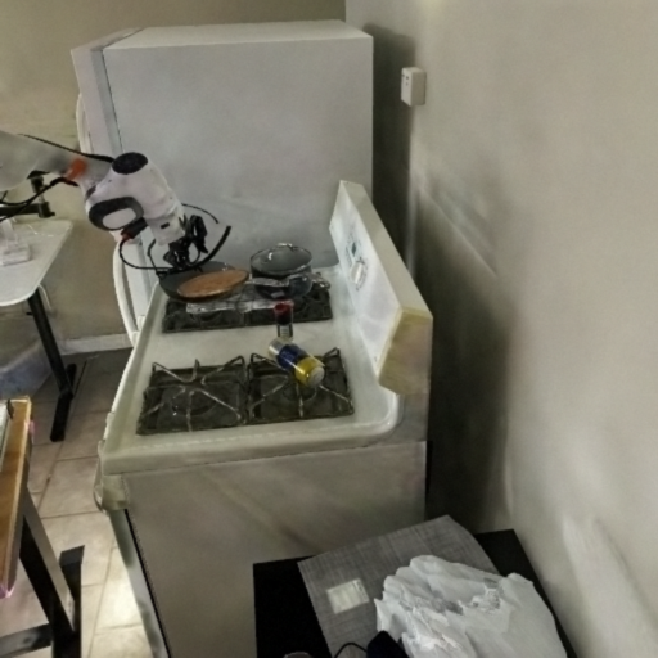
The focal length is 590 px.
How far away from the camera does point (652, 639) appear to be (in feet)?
2.455

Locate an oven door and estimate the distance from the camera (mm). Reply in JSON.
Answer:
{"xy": [120, 518], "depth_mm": 1194}

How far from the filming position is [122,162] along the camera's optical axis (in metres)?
1.213

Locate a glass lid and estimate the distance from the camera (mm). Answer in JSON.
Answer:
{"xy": [302, 258], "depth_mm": 1547}

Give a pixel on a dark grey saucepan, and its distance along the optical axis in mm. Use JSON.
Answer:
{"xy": [297, 279], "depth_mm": 1519}

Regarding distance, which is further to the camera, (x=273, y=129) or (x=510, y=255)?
(x=273, y=129)

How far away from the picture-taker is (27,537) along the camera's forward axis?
4.561ft

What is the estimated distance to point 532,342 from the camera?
3.321ft

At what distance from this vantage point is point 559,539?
3.220 ft

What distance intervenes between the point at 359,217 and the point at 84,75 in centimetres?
77.7

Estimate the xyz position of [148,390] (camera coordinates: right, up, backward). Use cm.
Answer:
(-37.8, -12.8, -124.6)

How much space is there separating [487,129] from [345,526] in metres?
0.848

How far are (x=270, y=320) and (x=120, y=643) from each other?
1.070 m

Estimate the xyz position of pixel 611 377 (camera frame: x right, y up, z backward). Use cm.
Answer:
(37.2, -6.4, -78.4)

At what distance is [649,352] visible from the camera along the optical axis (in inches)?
27.49

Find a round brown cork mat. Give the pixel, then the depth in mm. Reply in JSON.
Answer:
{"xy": [194, 287], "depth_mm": 1512}

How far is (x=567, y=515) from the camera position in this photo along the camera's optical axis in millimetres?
946

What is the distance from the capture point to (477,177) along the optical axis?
1.195 metres

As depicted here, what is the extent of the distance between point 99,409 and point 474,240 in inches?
81.71

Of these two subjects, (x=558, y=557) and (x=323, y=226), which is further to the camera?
(x=323, y=226)

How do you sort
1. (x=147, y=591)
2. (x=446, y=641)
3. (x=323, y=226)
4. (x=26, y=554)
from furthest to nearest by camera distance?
(x=323, y=226)
(x=26, y=554)
(x=147, y=591)
(x=446, y=641)
